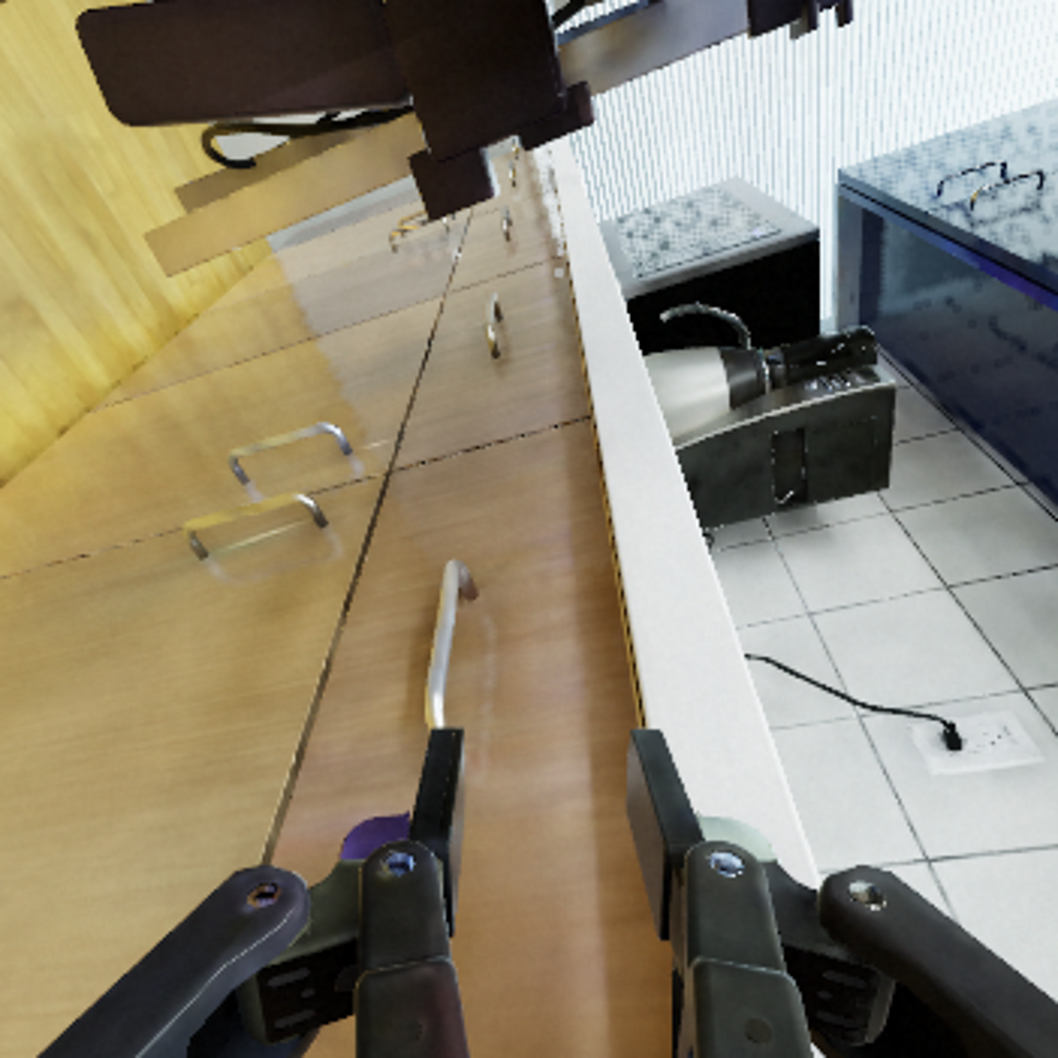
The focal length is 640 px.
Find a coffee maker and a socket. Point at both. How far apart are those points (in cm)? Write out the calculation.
Coffee maker: at (848, 402), depth ≈ 91.8 cm
Socket: at (987, 755), depth ≈ 77.5 cm
Difference across the image ≈ 47.9 cm
Depth difference = 91.8 − 77.5 = 14.3 cm
Total distance = √(difference across the image² + depth difference²) = √(47.9² + 14.3²) = 50.0 cm
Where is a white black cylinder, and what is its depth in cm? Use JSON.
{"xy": [730, 372], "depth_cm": 95.8}
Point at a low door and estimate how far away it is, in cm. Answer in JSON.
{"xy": [242, 327], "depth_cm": 105.2}
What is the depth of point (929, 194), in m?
1.174
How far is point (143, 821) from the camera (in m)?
0.299
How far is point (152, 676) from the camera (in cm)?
38.5
